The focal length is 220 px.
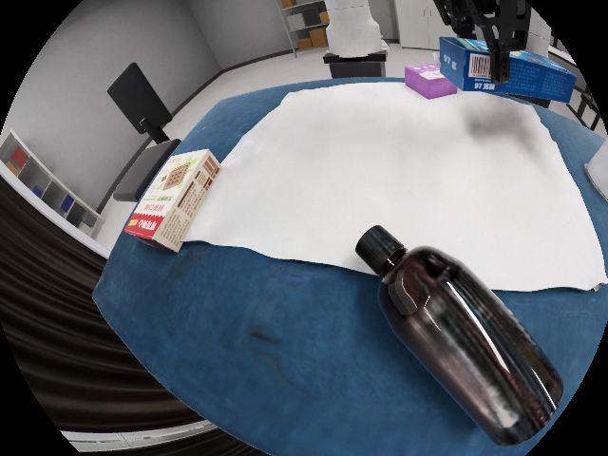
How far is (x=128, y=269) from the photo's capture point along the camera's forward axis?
0.271m

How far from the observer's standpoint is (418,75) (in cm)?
26.3

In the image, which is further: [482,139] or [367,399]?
[482,139]

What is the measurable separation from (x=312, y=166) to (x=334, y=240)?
103mm

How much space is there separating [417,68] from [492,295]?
36.6cm

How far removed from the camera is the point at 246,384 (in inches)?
6.00

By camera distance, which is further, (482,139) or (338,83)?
(338,83)

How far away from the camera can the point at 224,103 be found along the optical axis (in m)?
0.500

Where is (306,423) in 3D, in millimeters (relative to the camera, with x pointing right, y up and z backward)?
(2, -154, -124)

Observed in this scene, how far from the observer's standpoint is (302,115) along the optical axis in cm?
32.0

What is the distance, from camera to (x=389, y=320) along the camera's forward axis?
0.121m

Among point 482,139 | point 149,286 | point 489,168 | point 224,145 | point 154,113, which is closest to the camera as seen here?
point 489,168

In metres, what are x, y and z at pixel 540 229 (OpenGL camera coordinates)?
(0.242, -0.001, -0.130)

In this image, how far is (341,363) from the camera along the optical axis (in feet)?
0.479

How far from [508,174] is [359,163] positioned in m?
0.183

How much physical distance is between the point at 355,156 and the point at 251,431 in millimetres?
301

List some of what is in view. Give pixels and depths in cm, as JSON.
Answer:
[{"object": "blue box", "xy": [473, 68], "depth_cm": 11.6}, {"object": "dark brown bottle", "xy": [503, 375], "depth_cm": 6.1}]

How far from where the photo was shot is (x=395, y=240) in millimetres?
141
